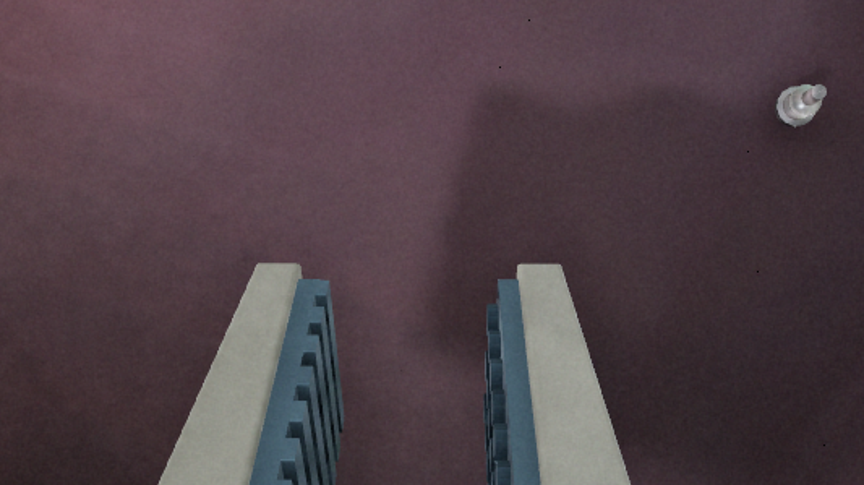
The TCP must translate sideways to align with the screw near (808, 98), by 0.057 metres to the right.
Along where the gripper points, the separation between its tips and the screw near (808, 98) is 0.052 metres.
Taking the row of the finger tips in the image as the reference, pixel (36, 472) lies below it.
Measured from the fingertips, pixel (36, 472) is 0.077 metres away.
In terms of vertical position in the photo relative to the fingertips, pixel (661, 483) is further down.
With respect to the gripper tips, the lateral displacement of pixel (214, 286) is 0.033 metres to the left.
